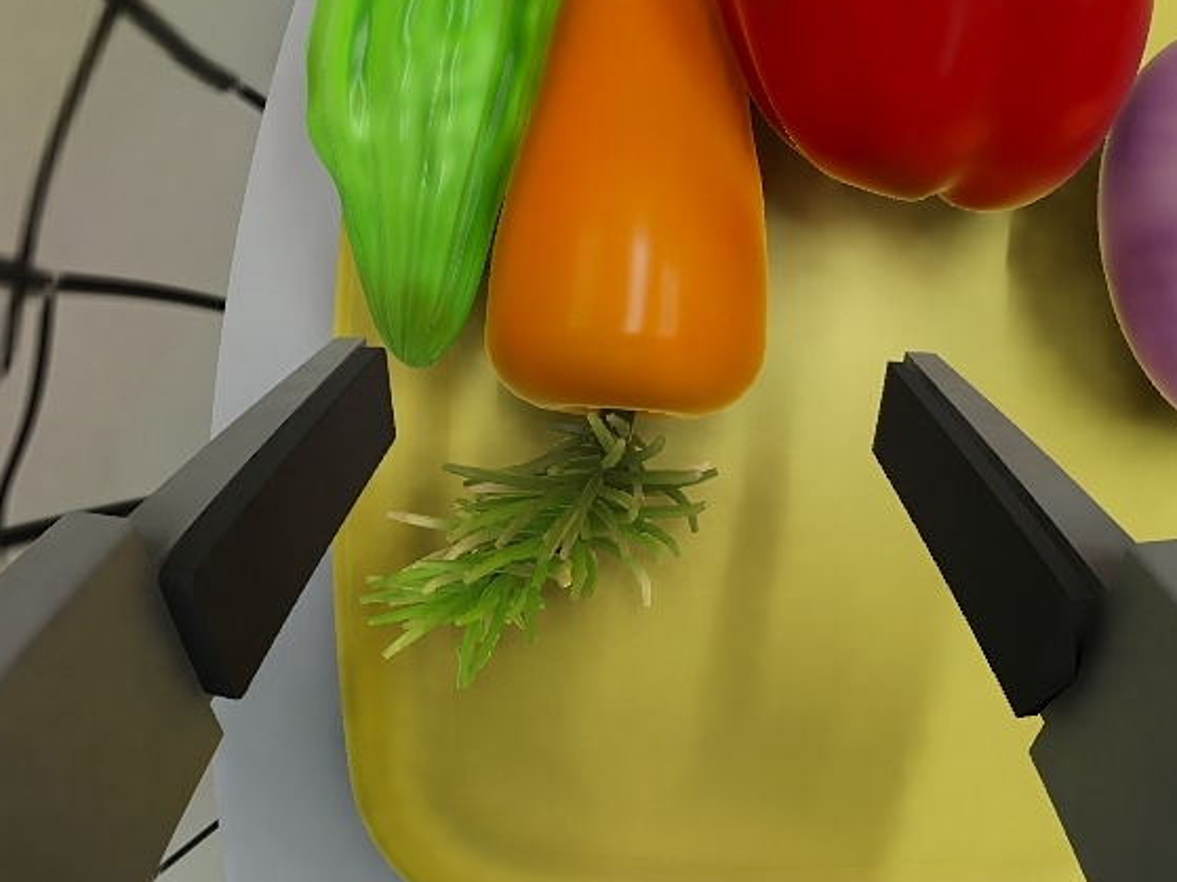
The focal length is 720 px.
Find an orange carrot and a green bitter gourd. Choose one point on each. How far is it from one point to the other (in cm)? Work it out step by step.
Orange carrot: at (588, 247), depth ~ 9.9 cm
Green bitter gourd: at (420, 118), depth ~ 9.9 cm
Offset in the image plane ~ 3.3 cm
Depth offset = 9.9 - 9.9 = 0.0 cm
Straight-line distance = sqrt(offset in the image plane**2 + depth offset**2) = sqrt(3.3**2 + 0.0**2) = 3.3 cm
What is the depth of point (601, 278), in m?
0.098
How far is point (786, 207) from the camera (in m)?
0.141
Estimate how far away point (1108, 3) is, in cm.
7.1
